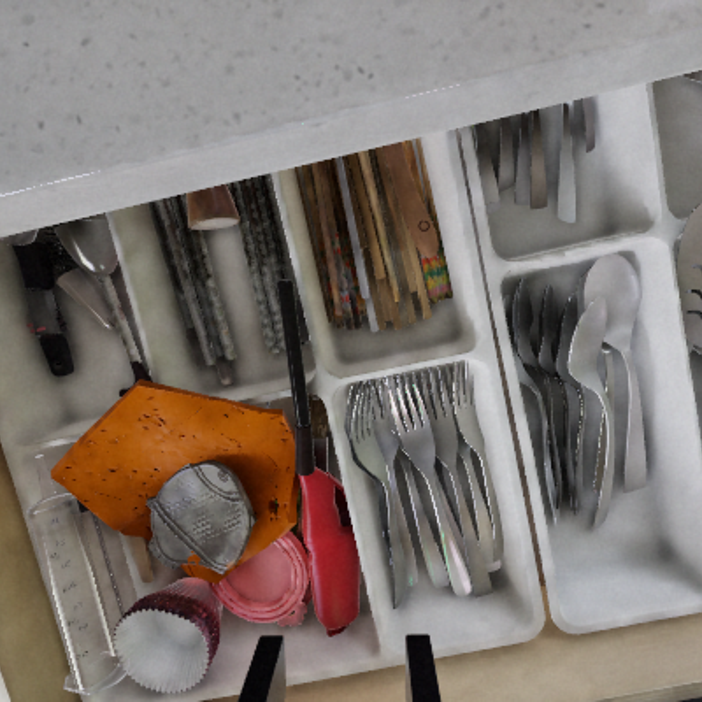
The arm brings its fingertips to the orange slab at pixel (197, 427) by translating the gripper 11.4 cm to the left, 2.3 cm up and 15.4 cm forward.
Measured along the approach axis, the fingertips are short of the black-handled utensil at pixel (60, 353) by 20.3 cm.
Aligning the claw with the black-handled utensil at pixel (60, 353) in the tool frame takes 24.5 cm to the left and 6.8 cm up.
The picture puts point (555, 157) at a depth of 29.9 cm.
